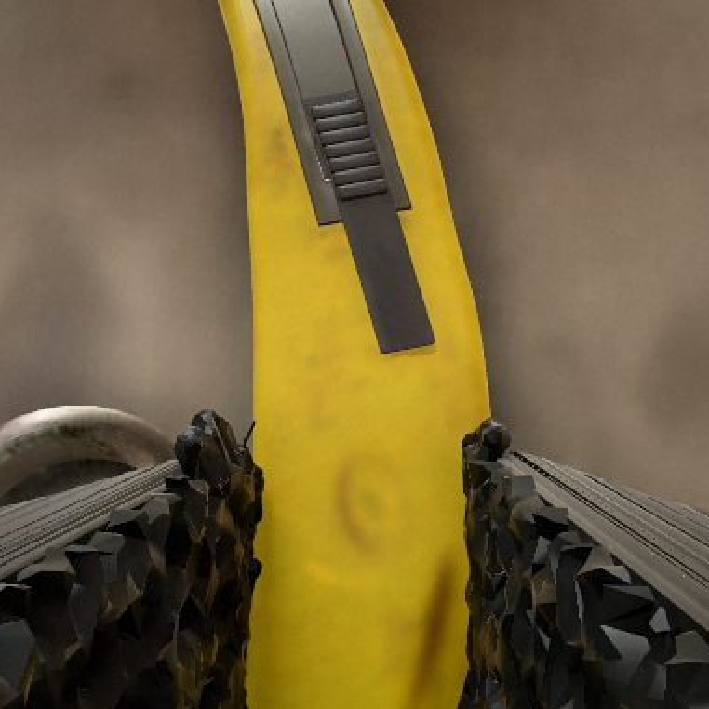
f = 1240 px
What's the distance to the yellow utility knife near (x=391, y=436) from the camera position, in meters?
Approx. 0.099 m.
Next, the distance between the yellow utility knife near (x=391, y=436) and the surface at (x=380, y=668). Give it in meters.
Approx. 0.018 m.
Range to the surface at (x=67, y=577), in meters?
Approx. 0.048 m.
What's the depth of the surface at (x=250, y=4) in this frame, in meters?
Approx. 0.112 m.
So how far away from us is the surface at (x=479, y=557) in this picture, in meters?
Approx. 0.083 m.
